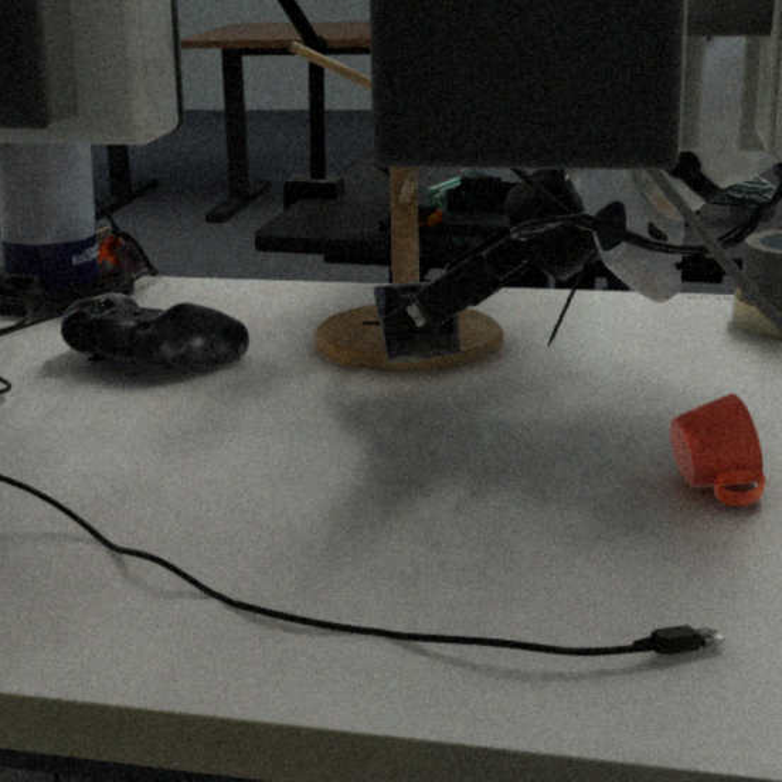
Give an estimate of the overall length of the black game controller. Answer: 15.7 cm.
